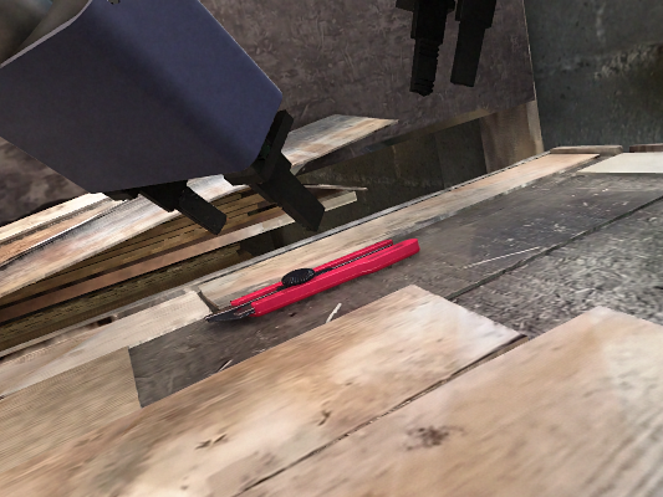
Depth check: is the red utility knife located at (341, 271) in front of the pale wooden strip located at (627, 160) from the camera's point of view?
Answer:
yes
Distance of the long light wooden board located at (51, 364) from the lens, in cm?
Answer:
34.3 cm
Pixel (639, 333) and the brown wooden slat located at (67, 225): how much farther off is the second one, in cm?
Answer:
22.7 cm
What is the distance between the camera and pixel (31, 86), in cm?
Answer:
20.8 cm
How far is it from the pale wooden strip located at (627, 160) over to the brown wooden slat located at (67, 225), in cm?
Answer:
49.6 cm
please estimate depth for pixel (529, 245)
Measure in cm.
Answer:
33.3 cm
